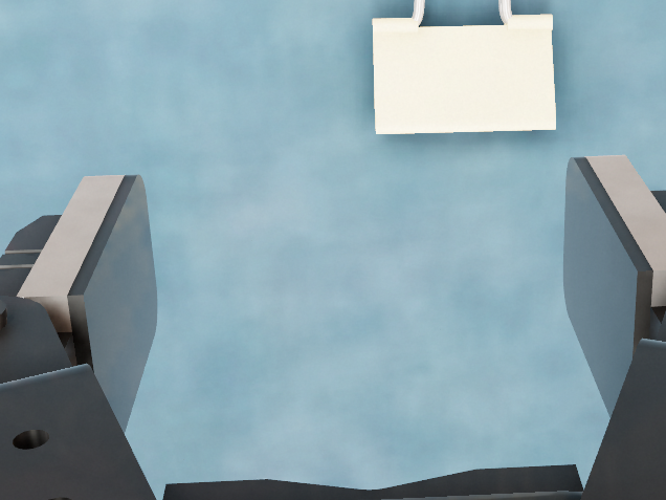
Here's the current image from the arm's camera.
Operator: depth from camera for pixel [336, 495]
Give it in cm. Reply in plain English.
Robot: Along the camera's viewing axis, pixel [336, 495] is 9.1 cm out.
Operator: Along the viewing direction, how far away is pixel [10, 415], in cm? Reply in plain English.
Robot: The photo places pixel [10, 415] at a depth of 9.0 cm.
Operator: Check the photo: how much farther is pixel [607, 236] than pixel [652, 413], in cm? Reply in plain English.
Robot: From the camera, pixel [607, 236] is more distant than pixel [652, 413] by 4.7 cm.
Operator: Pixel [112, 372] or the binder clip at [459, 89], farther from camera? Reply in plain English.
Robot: Of pixel [112, 372] and the binder clip at [459, 89], the one farther from the camera is the binder clip at [459, 89].
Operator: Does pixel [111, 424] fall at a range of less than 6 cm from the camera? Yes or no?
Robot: no
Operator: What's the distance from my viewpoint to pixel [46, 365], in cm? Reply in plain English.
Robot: The distance from the camera to pixel [46, 365] comes out to 10.7 cm.
